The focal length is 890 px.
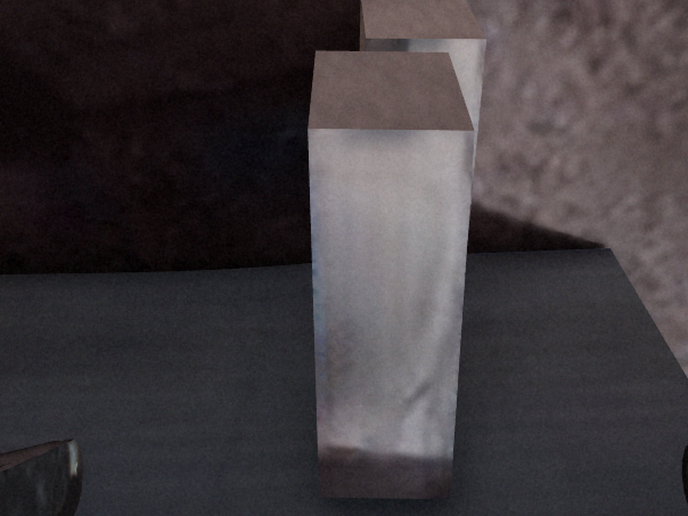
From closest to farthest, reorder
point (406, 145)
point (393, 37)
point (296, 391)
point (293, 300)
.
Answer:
point (406, 145)
point (393, 37)
point (296, 391)
point (293, 300)

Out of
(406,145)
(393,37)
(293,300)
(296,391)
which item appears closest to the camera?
(406,145)

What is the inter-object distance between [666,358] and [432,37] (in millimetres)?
99

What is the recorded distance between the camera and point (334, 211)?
142 mm

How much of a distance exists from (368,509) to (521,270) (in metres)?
0.102

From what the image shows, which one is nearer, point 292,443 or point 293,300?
point 292,443

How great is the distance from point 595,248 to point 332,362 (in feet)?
0.434

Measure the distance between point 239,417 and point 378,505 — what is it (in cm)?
4.0

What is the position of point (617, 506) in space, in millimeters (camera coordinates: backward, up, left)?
(-174, -48, -53)

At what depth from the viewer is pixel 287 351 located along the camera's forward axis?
219 millimetres

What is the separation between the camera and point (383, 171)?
0.455 feet

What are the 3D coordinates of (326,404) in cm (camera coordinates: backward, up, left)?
(-16.2, -2.7, 0.3)

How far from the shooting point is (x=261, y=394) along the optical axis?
20.5cm

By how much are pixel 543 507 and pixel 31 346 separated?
0.129 metres

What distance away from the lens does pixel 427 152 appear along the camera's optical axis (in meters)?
0.137

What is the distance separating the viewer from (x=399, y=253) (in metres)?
0.146

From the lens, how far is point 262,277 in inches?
9.85

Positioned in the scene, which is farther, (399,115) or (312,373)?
(312,373)

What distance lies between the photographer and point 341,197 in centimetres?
14.1

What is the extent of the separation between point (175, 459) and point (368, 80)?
89 mm

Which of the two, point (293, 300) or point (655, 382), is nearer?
point (655, 382)

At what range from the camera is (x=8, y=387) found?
20.7 centimetres

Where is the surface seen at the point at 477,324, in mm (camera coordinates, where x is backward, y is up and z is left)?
(-229, -17, -34)
